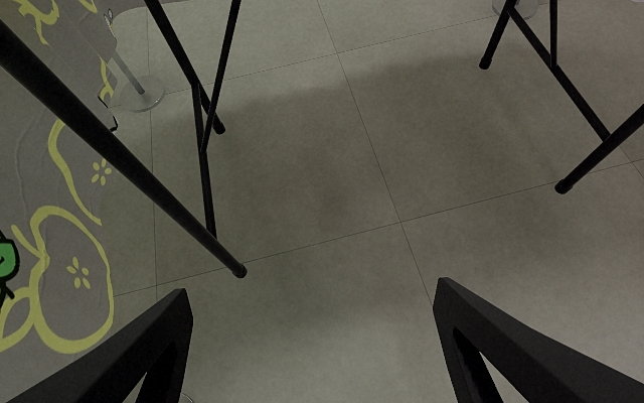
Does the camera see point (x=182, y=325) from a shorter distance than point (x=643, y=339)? yes
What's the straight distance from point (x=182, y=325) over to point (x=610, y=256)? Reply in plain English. I'd say 97.8 centimeters.
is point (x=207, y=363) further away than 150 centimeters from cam no
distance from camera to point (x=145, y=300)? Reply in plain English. It's about 83.5 centimeters away.
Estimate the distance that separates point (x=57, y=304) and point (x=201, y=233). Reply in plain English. The distance is about 22.7 centimeters.
